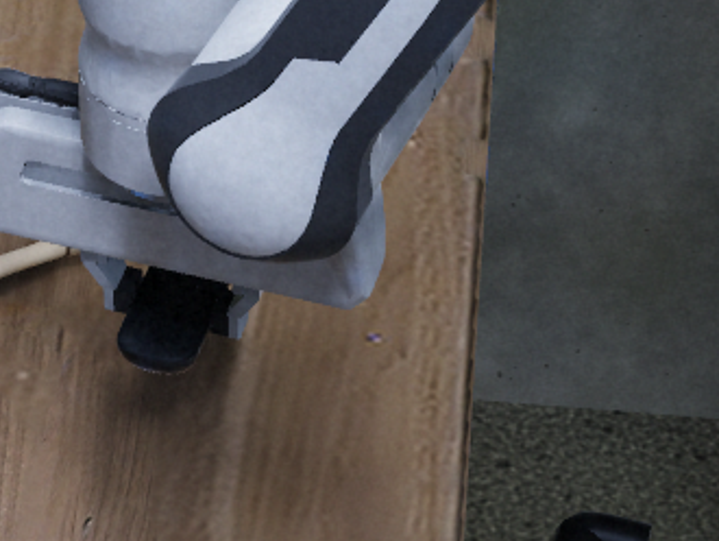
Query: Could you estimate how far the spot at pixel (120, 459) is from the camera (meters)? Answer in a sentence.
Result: In camera coordinates, the spot at pixel (120, 459) has a depth of 1.91 m.
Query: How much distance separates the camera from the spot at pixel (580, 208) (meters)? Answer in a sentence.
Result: Along the camera's viewing axis, the spot at pixel (580, 208) is 2.97 m out.
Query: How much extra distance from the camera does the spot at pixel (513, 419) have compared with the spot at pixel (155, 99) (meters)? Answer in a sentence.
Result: With the spot at pixel (155, 99) set to zero depth, the spot at pixel (513, 419) sits at 1.43 m.
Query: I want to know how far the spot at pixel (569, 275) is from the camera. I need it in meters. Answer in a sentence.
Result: The z-distance from the camera to the spot at pixel (569, 275) is 3.02 m.
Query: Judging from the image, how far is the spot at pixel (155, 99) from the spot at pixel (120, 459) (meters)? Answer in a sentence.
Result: The direct distance between the spot at pixel (155, 99) and the spot at pixel (120, 459) works out to 0.29 m.
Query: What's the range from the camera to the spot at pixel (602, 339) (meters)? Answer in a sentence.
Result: From the viewpoint of this photo, the spot at pixel (602, 339) is 3.07 m away.
